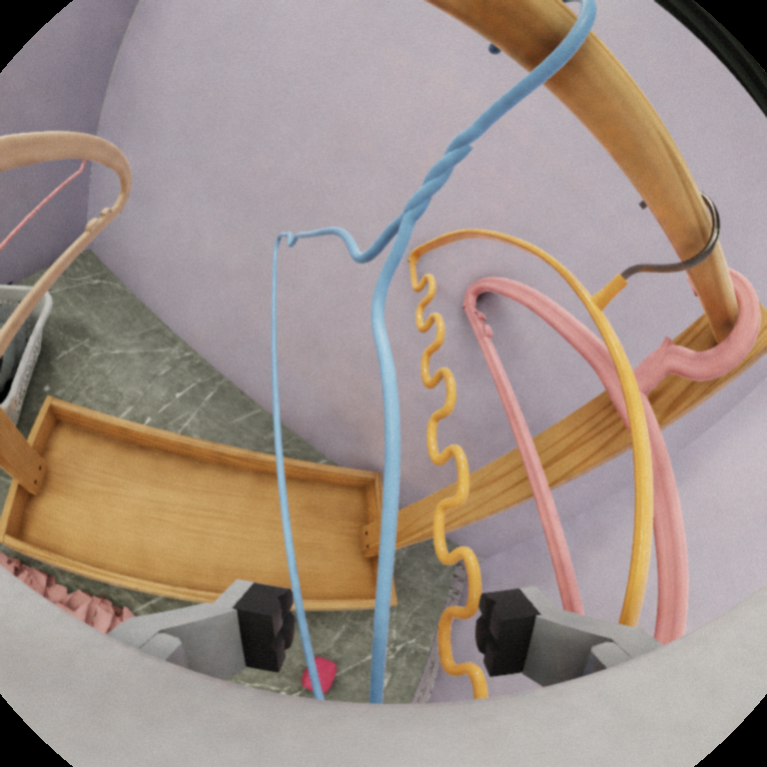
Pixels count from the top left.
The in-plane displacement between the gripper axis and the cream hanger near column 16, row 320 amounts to 0.226 m left and 0.104 m up.
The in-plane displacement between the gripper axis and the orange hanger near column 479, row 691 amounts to 0.039 m right and 0.063 m down.
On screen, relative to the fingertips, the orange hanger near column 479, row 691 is lower.
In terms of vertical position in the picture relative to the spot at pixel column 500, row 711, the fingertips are further up.
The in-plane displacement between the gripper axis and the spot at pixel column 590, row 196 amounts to 0.206 m right and 0.268 m up.
